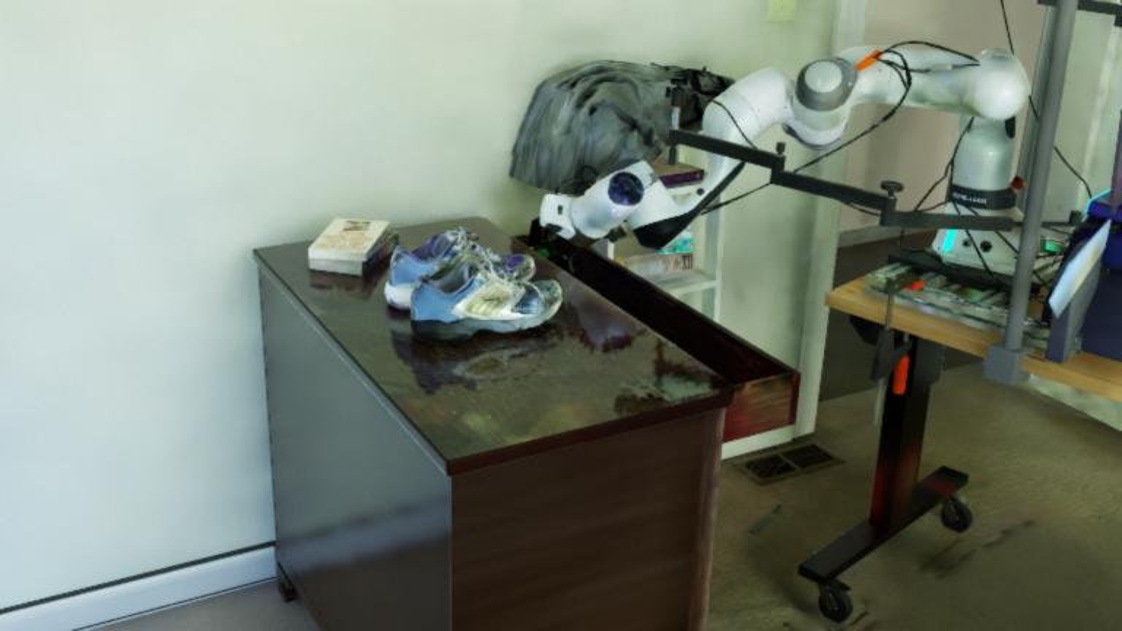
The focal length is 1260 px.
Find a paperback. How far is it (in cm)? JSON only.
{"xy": [339, 266], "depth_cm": 228.4}
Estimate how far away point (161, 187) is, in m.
2.335
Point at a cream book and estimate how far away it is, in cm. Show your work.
Pixel: (338, 241)
Edge pixels: (318, 237), (381, 241)
Span in the image = √((381 − 318)² + (241 − 237)²) = 63 px
Real span ≈ 11.6 cm
Distance from the camera = focal length × real span / span in the image = 1260 × 11.6 / 63 = 232.0 cm
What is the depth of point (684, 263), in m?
2.814
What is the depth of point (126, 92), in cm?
224.5
